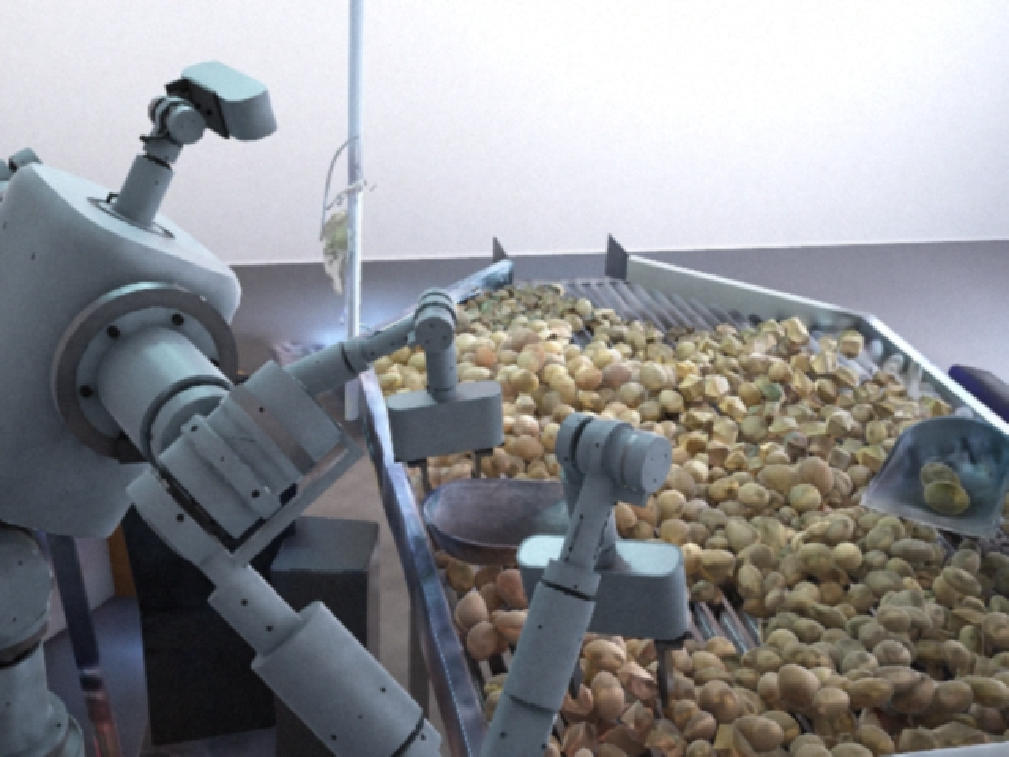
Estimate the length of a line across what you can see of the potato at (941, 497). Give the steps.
Physical size ≈ 5.6 cm
Opposite edges: (925, 497), (967, 497)
Size in pixels = 967 − 925 = 42 px
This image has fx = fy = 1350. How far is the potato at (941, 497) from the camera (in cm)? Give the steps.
Depth = focal length × physical size / size in pixels = 1350 × 5.6 / 42 = 180.0 cm
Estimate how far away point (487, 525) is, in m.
1.839
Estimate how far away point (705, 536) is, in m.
1.855
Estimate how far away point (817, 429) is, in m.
2.116
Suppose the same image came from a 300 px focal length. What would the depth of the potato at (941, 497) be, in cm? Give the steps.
Depth = focal length × physical size / size in pixels = 300 × 5.6 / 42 = 40.0 cm
